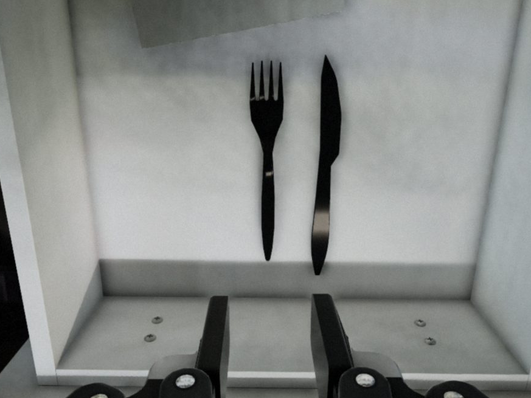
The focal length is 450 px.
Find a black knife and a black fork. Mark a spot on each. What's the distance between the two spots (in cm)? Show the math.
Black knife: pixel (331, 133), depth ~ 31.4 cm
Black fork: pixel (272, 110), depth ~ 31.1 cm
Gap across the image ~ 4.4 cm
Depth gap = 31.4 - 31.1 = 0.3 cm
Total distance = sqrt(gap across the image**2 + depth gap**2) = sqrt(4.4**2 + 0.3**2) = 4.4 cm
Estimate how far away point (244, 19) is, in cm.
29.3
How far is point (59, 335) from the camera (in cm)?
28.6
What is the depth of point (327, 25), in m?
0.295
